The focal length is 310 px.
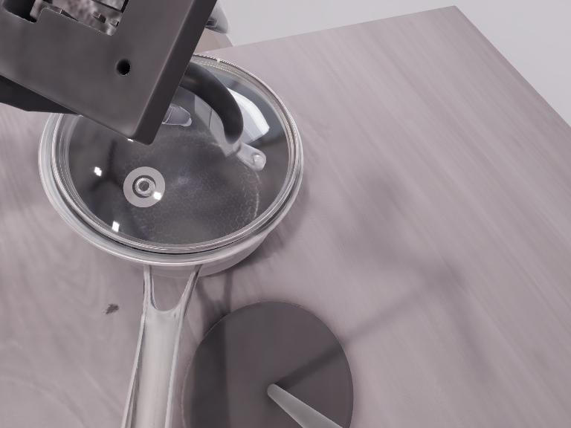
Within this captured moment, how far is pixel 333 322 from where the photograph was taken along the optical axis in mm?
252

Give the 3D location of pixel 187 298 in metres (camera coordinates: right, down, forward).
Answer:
(-0.051, 0.044, 0.159)

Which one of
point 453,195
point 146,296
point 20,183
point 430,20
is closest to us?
point 146,296

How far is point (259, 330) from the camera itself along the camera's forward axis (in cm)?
22.1

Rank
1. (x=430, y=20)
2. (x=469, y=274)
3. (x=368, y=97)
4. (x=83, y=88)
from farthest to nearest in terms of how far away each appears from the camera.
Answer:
(x=430, y=20), (x=368, y=97), (x=469, y=274), (x=83, y=88)

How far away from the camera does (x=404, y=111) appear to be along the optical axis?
1.209ft

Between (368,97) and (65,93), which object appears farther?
(368,97)

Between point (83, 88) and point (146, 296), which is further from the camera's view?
point (146, 296)

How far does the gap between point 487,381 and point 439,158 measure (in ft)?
0.74

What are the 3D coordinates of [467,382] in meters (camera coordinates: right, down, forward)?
(0.152, 0.140, 0.256)

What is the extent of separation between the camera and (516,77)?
0.45 m

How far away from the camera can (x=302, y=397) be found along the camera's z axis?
209 mm

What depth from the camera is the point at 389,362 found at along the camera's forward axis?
0.25 m

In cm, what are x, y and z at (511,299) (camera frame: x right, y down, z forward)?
(21.9, 8.3, 29.6)

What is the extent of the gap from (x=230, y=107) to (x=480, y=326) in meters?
0.29

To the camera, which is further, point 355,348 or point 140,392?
point 355,348

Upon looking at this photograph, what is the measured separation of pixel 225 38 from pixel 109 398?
1394 mm

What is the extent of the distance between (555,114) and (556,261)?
0.23 metres

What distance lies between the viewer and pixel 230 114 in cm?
15.1

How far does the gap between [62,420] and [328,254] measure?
0.713 feet

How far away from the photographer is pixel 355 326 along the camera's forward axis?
25.4cm

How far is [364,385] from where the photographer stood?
23.8 centimetres

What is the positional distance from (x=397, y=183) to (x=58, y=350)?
0.32 meters
